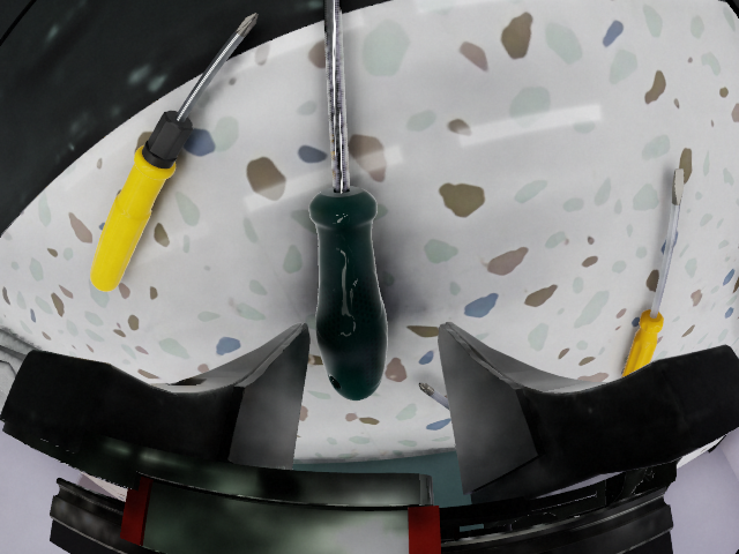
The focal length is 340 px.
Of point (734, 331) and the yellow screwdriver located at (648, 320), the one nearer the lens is the yellow screwdriver located at (648, 320).
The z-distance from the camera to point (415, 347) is 18cm.
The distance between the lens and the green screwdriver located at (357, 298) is 13cm.
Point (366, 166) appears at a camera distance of 12cm.
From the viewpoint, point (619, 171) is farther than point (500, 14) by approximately 3cm.
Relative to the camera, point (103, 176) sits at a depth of 12cm.
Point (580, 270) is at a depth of 15cm.
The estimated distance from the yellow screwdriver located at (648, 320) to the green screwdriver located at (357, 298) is 17cm.
